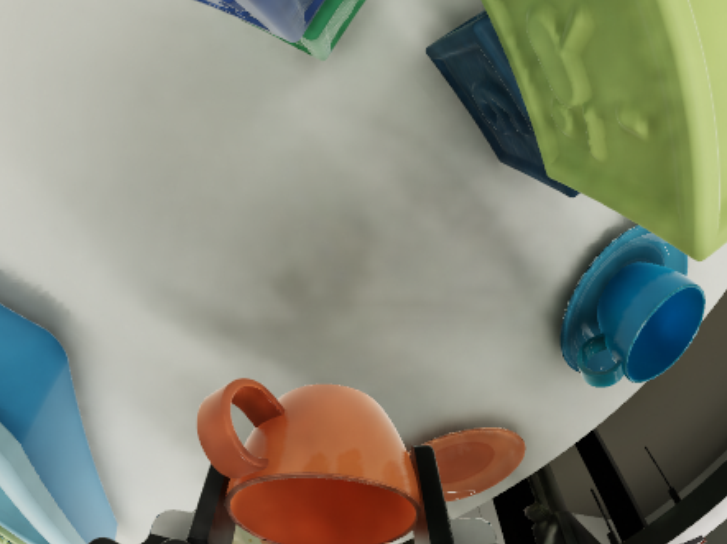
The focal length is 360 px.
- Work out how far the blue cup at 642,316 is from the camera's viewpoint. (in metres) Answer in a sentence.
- That's 0.128 m.
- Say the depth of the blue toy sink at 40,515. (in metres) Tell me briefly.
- Estimated at 0.105 m.
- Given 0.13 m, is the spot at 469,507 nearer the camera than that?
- No.
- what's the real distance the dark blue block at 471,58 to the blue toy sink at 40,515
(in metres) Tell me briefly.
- Estimated: 0.276 m.
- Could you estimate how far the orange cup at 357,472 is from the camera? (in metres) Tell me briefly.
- Roughly 0.080 m from the viewpoint.
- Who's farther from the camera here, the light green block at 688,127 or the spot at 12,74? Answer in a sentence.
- The more distant is the spot at 12,74.
